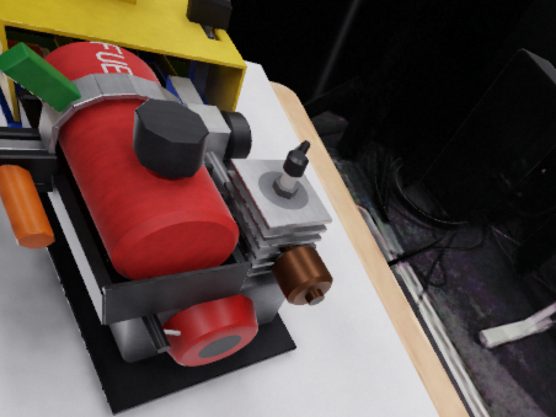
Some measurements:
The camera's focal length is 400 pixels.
Tell me if the tank at pixel (165, 181) is nearer to the camera than 300 millimetres. Yes
The surface at (138, 240) — depth? 220 millimetres
Depth reading at the orange cylinder at pixel (21, 198)? 250 millimetres
What's the 3D distance the orange cylinder at pixel (21, 198) to the surface at (111, 285)? 61 millimetres
Distance of the surface at (111, 285) from the lens? 228 millimetres
how far is it the tank at pixel (165, 181) to the surface at (226, 353) 143 millimetres
Camera distance of the surface at (187, 192)? 231 millimetres
So how far is the surface at (138, 240) from the surface at (142, 101)? 86 millimetres
